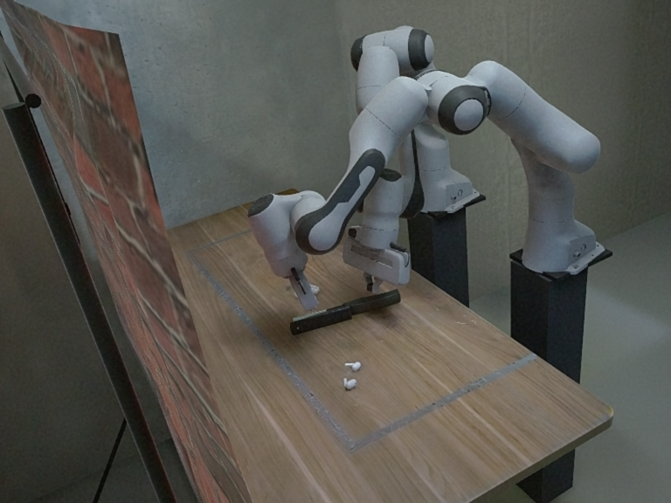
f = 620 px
How far away does the spot at pixel (x=110, y=188) sit from the point where this was shot, in metres?
=> 0.57 m, roughly.
Which has the lower depth value, the spot at pixel (x=212, y=154) or the spot at pixel (x=589, y=58)?
=> It looks like the spot at pixel (x=212, y=154) is nearer.
In three-dimensional space, how far apart are the spot at pixel (x=212, y=154) and the spot at pixel (x=134, y=93), in metres?
=> About 0.33 m apart.
In this picture, how far from the camera is the spot at pixel (x=528, y=2), in metres?
=> Looks like 2.57 m.
The spot at pixel (x=424, y=138) is how far from the camera, in metres?
=> It's roughly 1.92 m from the lens.
Length of the straight line joining the spot at pixel (x=589, y=58) and the spot at pixel (x=152, y=68), in metres?
=> Approximately 1.97 m.
Say the depth of the spot at pixel (x=134, y=93). Measure in metres.
=> Looks like 1.98 m.
Tell me the distance from the viewpoint to the spot at pixel (x=152, y=68). Measure in metres.
=> I'd say 1.97 m.
